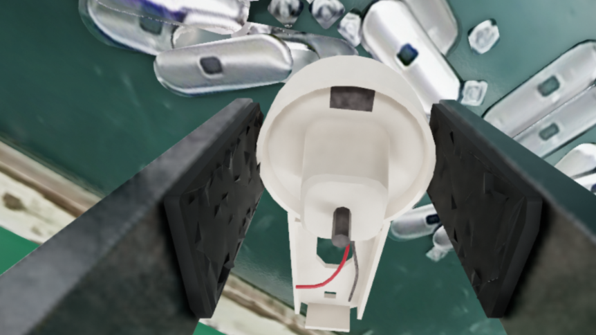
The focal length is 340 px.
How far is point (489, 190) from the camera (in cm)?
5.3
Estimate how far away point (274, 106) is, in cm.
7.7
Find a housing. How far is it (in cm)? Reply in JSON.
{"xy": [369, 162], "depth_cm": 7.0}
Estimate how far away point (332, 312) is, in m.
0.13
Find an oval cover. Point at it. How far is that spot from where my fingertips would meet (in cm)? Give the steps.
Where the fingertips would meet: pixel (345, 143), depth: about 9.3 cm
Oval cover: pixel (205, 66), depth: about 12.8 cm
Forward = object depth - fingertip depth = 12.8 - 9.3 = 3.5 cm
Right of the fingertips: about -5.2 cm
Down from the fingertips: about -3.5 cm
Straight-line distance = sqrt(forward^2 + right^2 + down^2) = sqrt(3.5^2 + (-5.2)^2 + (-3.5)^2) = 7.2 cm
